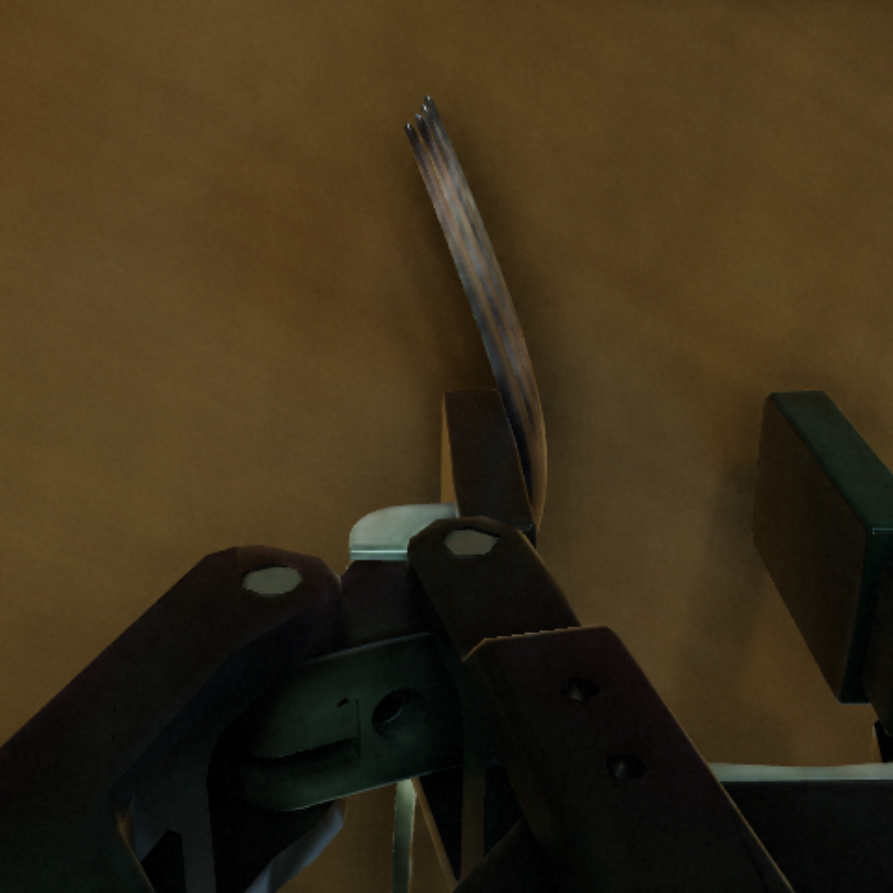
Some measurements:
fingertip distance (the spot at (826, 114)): 4.9 cm.
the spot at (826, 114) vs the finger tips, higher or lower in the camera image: Higher.
